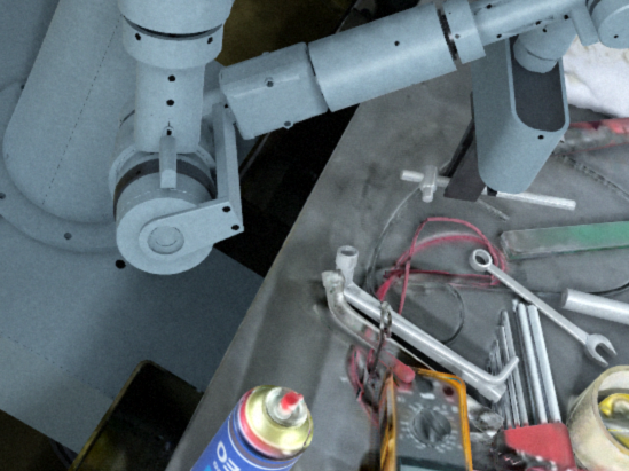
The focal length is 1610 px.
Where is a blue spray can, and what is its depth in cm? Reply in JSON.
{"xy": [275, 445], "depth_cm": 107.0}
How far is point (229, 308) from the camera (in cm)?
186.7
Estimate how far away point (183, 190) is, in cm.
106.7
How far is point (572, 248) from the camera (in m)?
1.50
